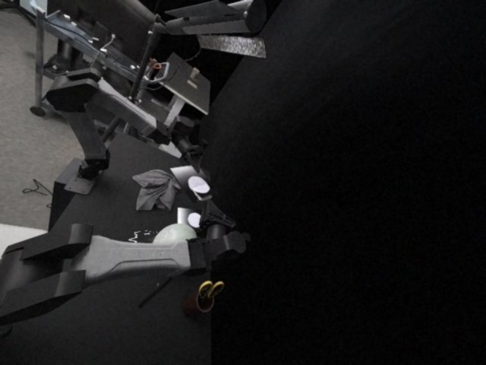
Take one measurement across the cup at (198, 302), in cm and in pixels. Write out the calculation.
Physical size ≈ 12.8 cm
Endpoints: (182, 308), (214, 297)
Size in pixels = sqrt((214 - 182)^2 + (308 - 297)^2) = 34 px
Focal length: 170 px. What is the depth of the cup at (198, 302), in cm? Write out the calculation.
Depth = focal length * physical size / size in pixels = 170 * 12.8 / 34 = 64.0 cm
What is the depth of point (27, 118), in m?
1.41
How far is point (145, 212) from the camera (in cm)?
77.0
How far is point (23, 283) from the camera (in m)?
0.21
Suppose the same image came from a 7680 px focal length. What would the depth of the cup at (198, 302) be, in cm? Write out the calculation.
Depth = focal length * physical size / size in pixels = 7680 * 12.8 / 34 = 2891.3 cm
